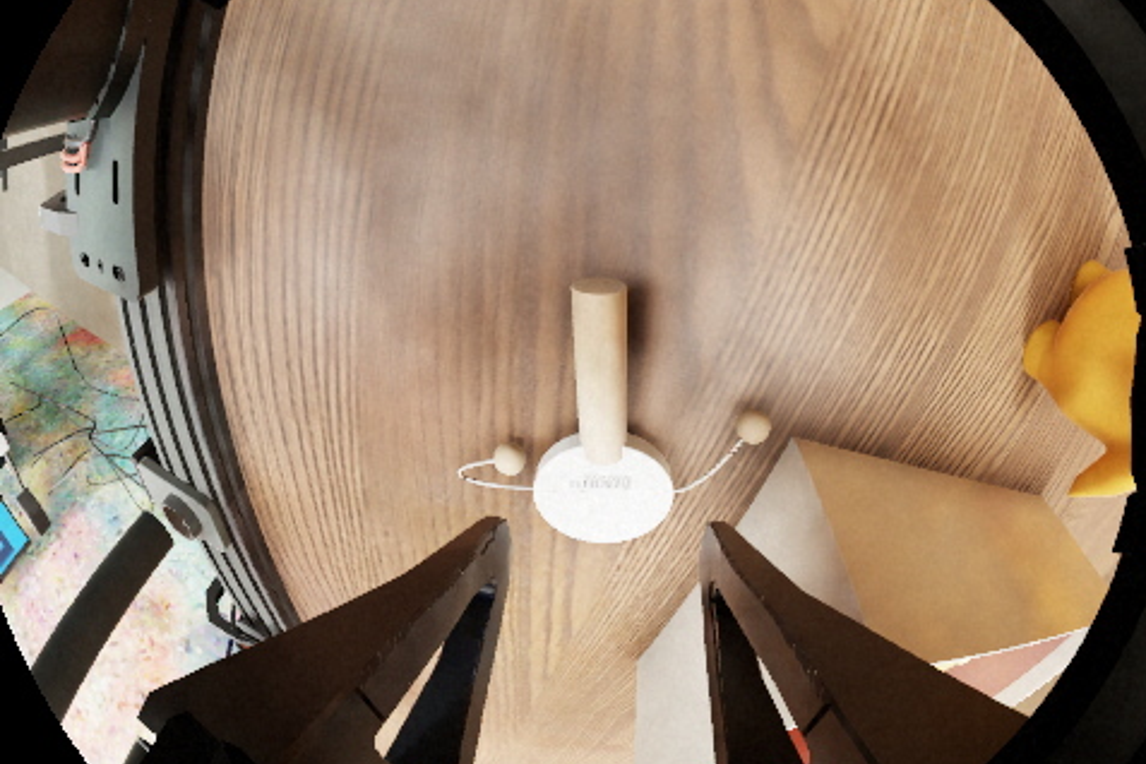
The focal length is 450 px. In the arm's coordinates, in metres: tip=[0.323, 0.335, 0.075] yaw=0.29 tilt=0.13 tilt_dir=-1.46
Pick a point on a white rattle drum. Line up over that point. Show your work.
White rattle drum: pixel (597, 486)
Going straight down, the gripper lands at: (614, 426)
Gap right in the image ~ -0.006 m
Gap up in the image ~ -0.027 m
Image right, in the arm's axes = (cos(yaw), sin(yaw)) = (cos(0.29), sin(0.29)) = (0.958, 0.286)
Image up, in the arm's axes = (-sin(yaw), cos(yaw)) = (-0.286, 0.958)
Move = gap right * image right + gap up * image up = -0.006 * (0.958, 0.286) + (-0.027) * (-0.286, 0.958) = (0.002, -0.028) m
New position = tip + move = (0.323, 0.335) + (0.002, -0.028) = (0.325, 0.307) m
Distance to move = sqrt(0.002**2 + (-0.028)**2) = 0.028 m
Already lined up (within 0.02 m)? 0.028 >= 0.02, so no
